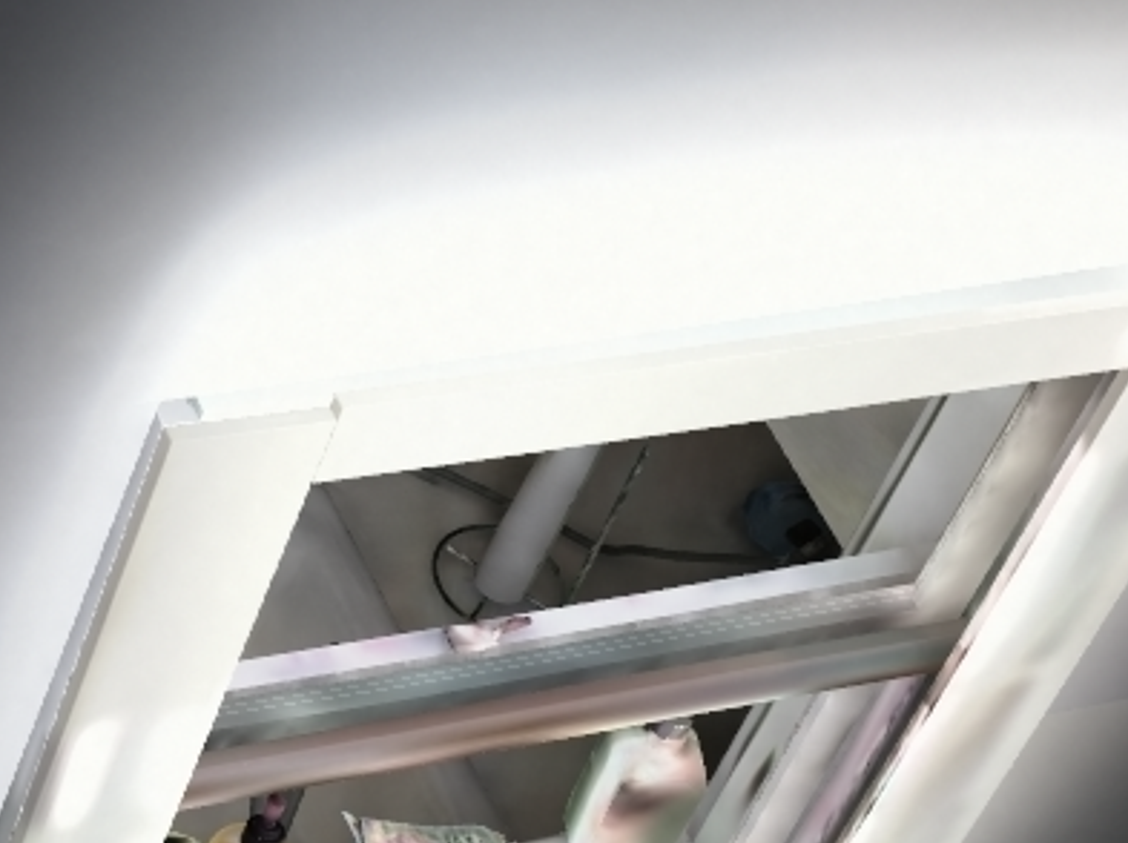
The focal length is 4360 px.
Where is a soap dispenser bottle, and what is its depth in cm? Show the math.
Position in the image: (618, 807)
Endpoints: (581, 774), (685, 826)
Apparent size = √((685 − 581)² + (826 − 774)²) = 116 px
True size ≈ 8.9 cm
Depth = focal length × true size ÷ apparent size = 4360 × 8.9 ÷ 116 = 334.5 cm
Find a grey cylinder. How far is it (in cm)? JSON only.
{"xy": [506, 554], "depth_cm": 383.5}
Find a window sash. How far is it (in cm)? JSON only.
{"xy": [805, 775], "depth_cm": 318.0}
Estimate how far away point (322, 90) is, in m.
2.199
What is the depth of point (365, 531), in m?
3.890
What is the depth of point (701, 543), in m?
4.010
